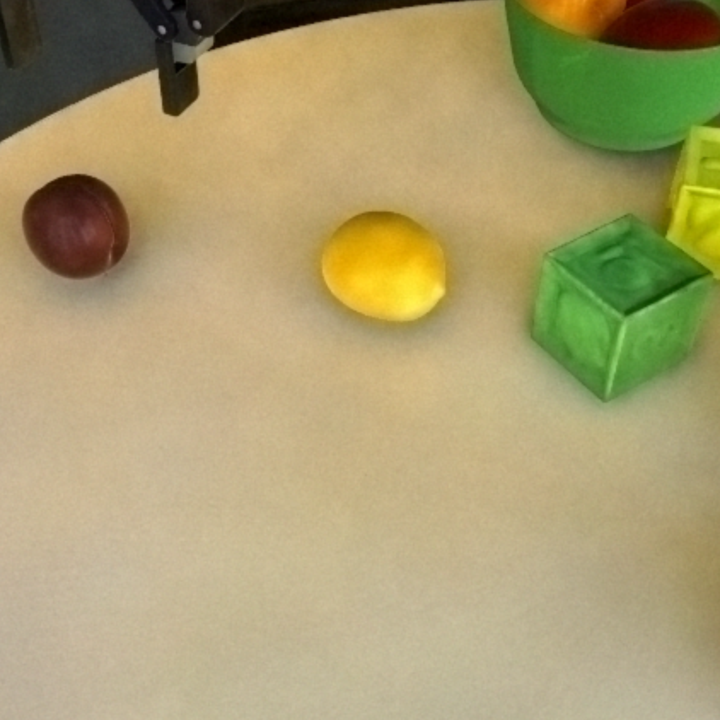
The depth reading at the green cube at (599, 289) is 0.491 m.
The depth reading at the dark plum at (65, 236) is 0.533 m.
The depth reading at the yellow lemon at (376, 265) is 0.511 m.
